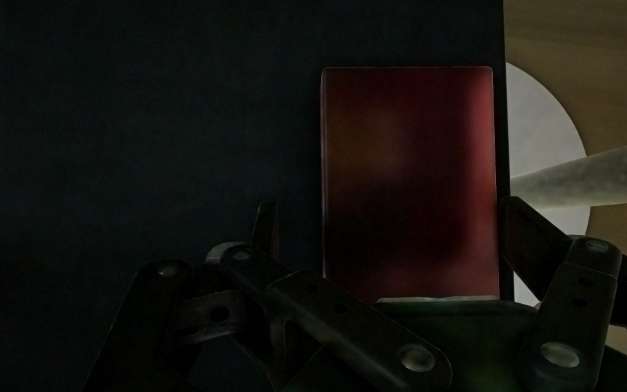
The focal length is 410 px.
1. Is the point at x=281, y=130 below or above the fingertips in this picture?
above
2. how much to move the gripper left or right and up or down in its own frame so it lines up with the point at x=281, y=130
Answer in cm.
left 4.2 and up 2.7
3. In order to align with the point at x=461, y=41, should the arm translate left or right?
right
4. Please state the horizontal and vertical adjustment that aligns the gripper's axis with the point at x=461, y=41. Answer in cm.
right 3.9 and up 6.3
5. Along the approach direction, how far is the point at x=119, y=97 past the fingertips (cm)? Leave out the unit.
3.0
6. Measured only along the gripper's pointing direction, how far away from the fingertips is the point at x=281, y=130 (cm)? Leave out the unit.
2.4
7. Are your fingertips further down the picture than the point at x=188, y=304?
no
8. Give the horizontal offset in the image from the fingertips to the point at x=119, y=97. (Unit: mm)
left 112
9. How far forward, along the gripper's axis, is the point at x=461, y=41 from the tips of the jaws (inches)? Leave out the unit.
1.6
